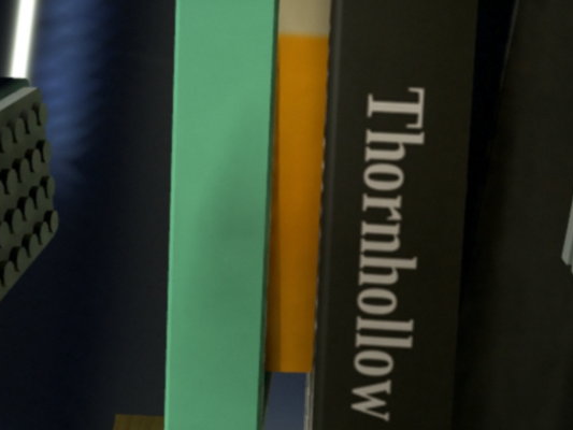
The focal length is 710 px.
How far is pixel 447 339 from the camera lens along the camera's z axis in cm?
12.1

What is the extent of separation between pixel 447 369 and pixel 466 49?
5.4 cm

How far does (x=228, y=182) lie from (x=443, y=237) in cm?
3.7

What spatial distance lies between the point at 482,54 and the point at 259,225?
9.2 centimetres

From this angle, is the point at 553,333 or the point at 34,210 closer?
the point at 34,210

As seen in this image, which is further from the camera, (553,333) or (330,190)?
(553,333)

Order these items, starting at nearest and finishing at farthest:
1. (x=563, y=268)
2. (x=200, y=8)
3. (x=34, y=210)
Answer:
(x=34, y=210), (x=200, y=8), (x=563, y=268)

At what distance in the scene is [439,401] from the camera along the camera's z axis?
0.401 feet

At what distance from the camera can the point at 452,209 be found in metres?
0.119

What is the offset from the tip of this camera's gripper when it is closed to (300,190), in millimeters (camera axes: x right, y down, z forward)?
(-2, 5, 17)

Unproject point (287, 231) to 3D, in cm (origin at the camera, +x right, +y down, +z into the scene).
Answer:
(0.0, 0.3, 12.4)

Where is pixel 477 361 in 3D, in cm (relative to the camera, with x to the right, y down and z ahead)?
(4.4, 3.4, 16.6)

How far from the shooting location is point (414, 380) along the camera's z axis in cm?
12.2

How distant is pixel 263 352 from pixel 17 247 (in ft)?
0.166

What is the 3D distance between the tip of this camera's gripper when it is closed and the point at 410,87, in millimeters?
23

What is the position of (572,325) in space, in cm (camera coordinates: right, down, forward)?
(6.6, 2.5, 16.4)

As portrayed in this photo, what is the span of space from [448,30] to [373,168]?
0.083ft

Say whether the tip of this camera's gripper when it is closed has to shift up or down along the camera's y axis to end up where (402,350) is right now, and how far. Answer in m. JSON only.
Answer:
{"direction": "down", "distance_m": 0.032}

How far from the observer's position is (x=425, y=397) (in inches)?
4.81

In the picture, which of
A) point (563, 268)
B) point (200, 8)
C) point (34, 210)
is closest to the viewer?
point (34, 210)

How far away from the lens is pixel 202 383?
0.410 ft

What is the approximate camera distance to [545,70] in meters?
0.159

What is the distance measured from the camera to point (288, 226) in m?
0.124

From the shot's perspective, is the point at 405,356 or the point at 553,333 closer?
the point at 405,356

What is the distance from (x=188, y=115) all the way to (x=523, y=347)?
0.317ft

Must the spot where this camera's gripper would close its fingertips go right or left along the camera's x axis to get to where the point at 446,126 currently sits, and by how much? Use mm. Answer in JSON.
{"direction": "right", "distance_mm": 23}

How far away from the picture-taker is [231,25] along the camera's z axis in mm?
118
